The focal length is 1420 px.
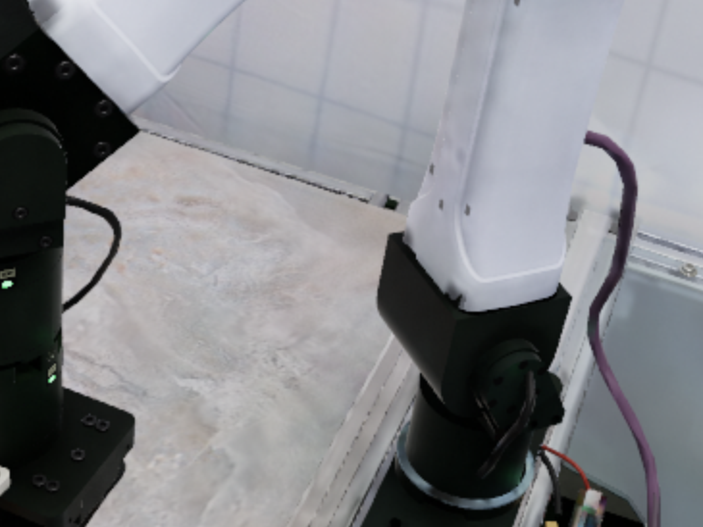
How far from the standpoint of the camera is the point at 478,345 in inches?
25.05

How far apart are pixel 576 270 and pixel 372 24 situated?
0.733 feet

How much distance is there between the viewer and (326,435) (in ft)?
2.55

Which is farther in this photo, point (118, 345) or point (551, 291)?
point (118, 345)

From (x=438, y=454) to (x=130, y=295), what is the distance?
24.1 cm

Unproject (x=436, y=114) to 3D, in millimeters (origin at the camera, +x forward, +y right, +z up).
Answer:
(1007, 60, 107)

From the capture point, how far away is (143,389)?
2.583ft

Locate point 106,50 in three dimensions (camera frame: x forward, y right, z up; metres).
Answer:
(0.458, -0.079, 0.069)

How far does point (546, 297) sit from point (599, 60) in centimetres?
11.8

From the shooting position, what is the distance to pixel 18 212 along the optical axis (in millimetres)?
462

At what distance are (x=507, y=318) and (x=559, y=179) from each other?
0.225 ft

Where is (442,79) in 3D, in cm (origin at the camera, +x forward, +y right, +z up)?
(99.0, 6.4, 12.9)

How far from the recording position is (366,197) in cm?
99.3

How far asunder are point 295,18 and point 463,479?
42.1 centimetres

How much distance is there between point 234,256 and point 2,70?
456 mm

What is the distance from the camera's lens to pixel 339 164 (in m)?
1.06

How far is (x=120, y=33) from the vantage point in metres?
0.46

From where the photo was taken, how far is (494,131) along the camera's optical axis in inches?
22.76

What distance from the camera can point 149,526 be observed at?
27.93 inches
